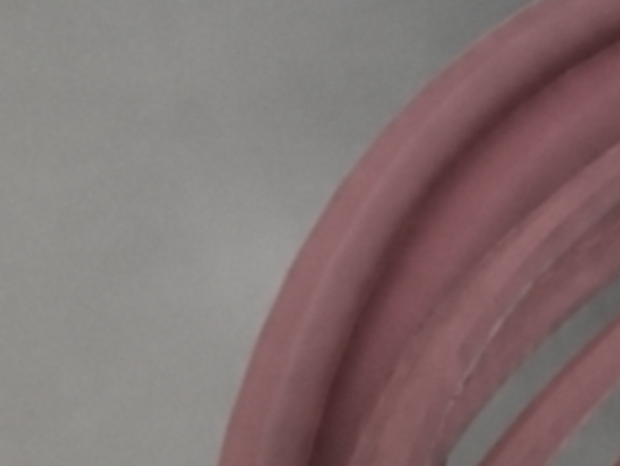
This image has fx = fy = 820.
The spot at column 510, row 458 has a depth from the camera of 0.063 meters.
The spot at column 593, row 265 sits 0.075 meters from the camera.
Seen from the camera, the spot at column 53, row 130 lies at a depth of 0.202 meters.
The spot at column 510, row 218 sits 0.082 meters from the camera.
Of the pair the spot at column 614, row 378 and the spot at column 152, row 123, the one farther out is the spot at column 152, row 123.
